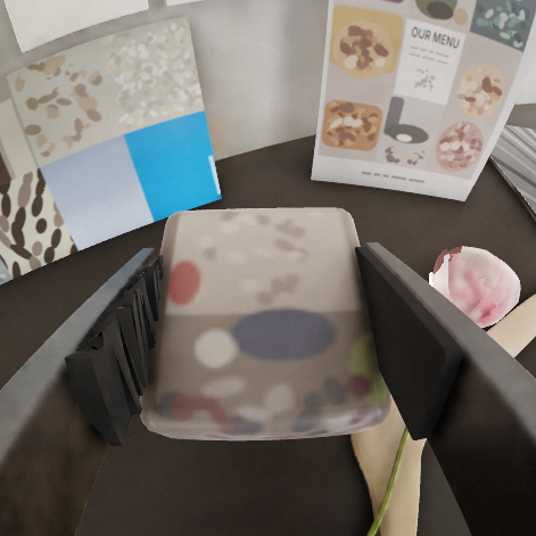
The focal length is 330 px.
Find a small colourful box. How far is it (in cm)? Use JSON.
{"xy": [279, 304], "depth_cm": 7.3}
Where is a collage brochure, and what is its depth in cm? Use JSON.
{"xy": [9, 207], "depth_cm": 18.4}
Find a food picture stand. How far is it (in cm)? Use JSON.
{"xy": [444, 108], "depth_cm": 18.7}
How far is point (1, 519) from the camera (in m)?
0.018
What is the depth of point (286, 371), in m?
0.064
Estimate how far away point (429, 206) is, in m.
0.243
